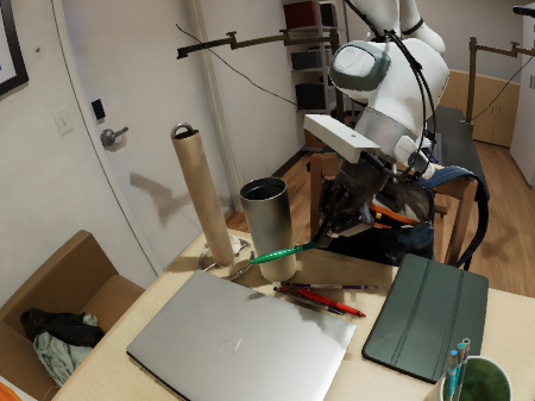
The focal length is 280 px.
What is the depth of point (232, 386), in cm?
36.3
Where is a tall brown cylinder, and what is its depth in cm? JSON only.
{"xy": [206, 205], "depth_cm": 48.9}
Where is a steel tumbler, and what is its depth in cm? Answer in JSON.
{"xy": [268, 238], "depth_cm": 46.6}
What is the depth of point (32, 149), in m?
0.733
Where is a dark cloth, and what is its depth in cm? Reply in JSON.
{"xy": [60, 323], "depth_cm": 74.4}
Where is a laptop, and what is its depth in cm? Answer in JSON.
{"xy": [230, 336], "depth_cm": 43.3}
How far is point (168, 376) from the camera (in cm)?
38.2
